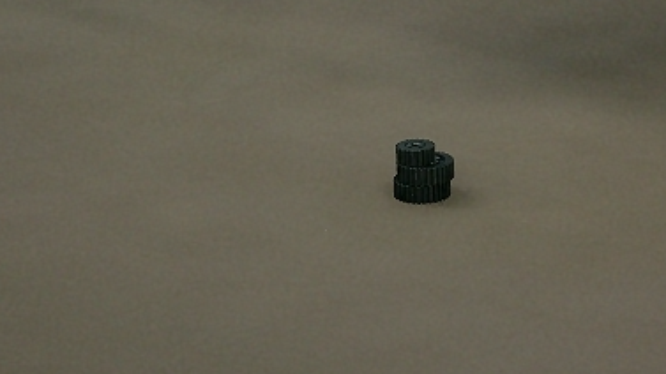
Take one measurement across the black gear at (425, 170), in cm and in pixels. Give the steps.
True size ~ 3.2 cm
Edges: (397, 176), (453, 165)
Size in pixels = sqrt((453 - 397)**2 + (176 - 165)**2) = 57 px
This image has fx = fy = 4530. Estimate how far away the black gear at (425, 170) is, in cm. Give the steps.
Distance = focal length * true size / size in pixels = 4530 * 3.2 / 57 = 254.3 cm
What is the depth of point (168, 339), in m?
2.361
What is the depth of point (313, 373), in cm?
230.8
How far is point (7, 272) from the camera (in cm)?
246.5
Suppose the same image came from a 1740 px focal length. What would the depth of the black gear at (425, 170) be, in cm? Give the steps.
Distance = focal length * true size / size in pixels = 1740 * 3.2 / 57 = 97.7 cm
